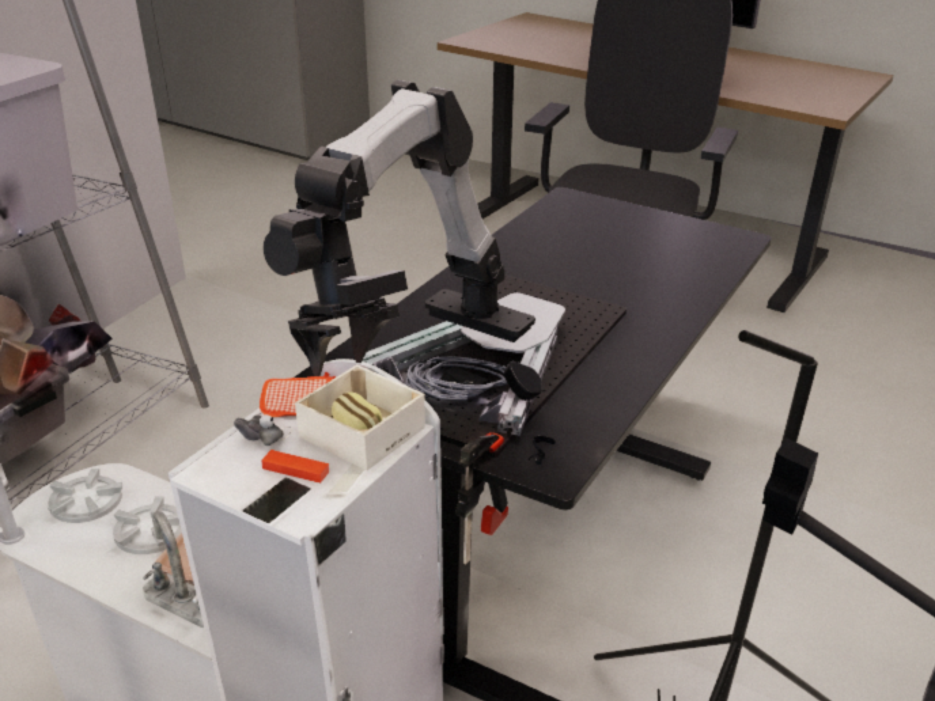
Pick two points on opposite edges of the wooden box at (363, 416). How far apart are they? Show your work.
Physical size ≈ 15.5 cm
Endpoints: (312, 391), (408, 438)
Size in the image = sqrt((408 - 312)^2 + (438 - 391)^2) = 107 px
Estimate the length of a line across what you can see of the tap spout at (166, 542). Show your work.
Physical size ≈ 15.8 cm
Endpoints: (156, 510), (185, 597)
Size in the image = sqrt((185 - 156)^2 + (597 - 510)^2) = 92 px
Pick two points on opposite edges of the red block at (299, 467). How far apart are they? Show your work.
Physical size ≈ 9.6 cm
Endpoints: (262, 458), (327, 474)
Size in the image = sqrt((327 - 262)^2 + (474 - 458)^2) = 67 px
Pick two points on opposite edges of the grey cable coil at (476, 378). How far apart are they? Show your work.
Physical size ≈ 24.7 cm
Endpoints: (406, 378), (540, 378)
Size in the image = 540 - 406 = 134 px
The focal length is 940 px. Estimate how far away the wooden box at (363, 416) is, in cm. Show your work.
Depth = focal length * physical size / size in the image = 940 * 15.5 / 107 = 136.2 cm
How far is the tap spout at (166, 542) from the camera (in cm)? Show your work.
Depth = focal length * physical size / size in the image = 940 * 15.8 / 92 = 161.4 cm
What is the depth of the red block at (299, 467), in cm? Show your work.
Depth = focal length * physical size / size in the image = 940 * 9.6 / 67 = 134.7 cm
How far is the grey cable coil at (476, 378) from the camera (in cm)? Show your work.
Depth = focal length * physical size / size in the image = 940 * 24.7 / 134 = 173.3 cm
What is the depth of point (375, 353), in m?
1.731
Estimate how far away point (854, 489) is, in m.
2.714
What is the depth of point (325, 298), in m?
1.253
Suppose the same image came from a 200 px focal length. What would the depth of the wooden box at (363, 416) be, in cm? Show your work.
Depth = focal length * physical size / size in the image = 200 * 15.5 / 107 = 29.0 cm
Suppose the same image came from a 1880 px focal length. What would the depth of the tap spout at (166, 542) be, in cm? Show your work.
Depth = focal length * physical size / size in the image = 1880 * 15.8 / 92 = 322.9 cm
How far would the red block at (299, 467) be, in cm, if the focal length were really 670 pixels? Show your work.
Depth = focal length * physical size / size in the image = 670 * 9.6 / 67 = 96.0 cm
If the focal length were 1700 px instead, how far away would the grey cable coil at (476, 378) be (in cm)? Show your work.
Depth = focal length * physical size / size in the image = 1700 * 24.7 / 134 = 313.4 cm
